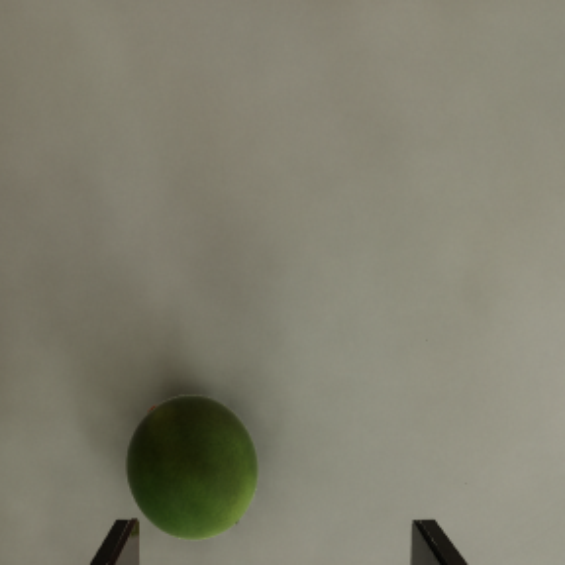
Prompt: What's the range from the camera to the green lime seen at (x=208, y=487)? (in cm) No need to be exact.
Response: It's roughly 18 cm from the lens.

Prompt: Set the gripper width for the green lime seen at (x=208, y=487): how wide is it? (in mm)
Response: The green lime seen at (x=208, y=487): about 56 mm.

